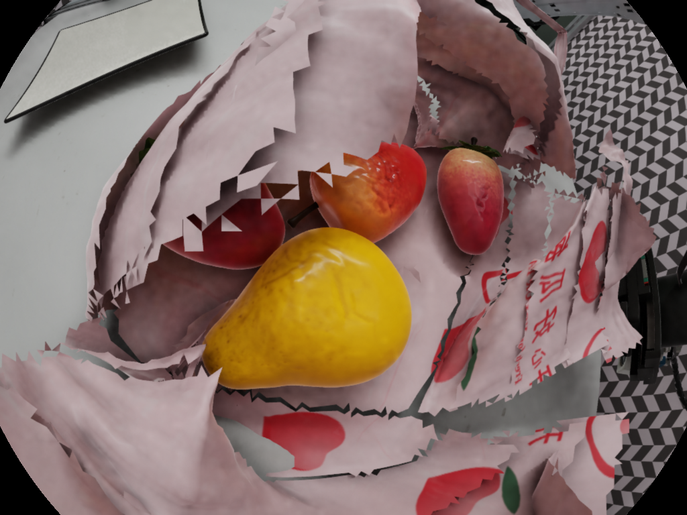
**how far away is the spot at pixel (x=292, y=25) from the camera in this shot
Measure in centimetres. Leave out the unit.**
6.3

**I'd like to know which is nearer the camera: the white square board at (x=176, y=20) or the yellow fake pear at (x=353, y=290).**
yellow fake pear

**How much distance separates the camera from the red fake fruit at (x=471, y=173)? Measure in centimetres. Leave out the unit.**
14.3

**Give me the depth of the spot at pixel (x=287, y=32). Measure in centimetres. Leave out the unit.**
6.3

